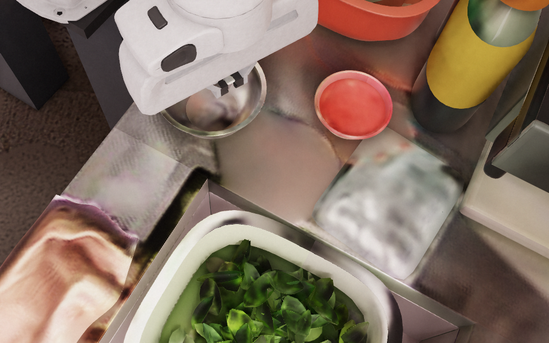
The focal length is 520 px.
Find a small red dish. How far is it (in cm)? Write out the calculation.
Pixel: (349, 111)
Edges: (314, 104), (392, 104)
Apparent size = 392 - 314 = 78 px
Real size: about 9.7 cm
Depth = focal length * real size / apparent size = 520 * 9.7 / 78 = 64.7 cm
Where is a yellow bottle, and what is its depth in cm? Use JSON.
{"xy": [504, 29], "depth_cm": 50.2}
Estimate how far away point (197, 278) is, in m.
0.630
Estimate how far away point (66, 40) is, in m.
1.650
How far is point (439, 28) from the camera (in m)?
0.715
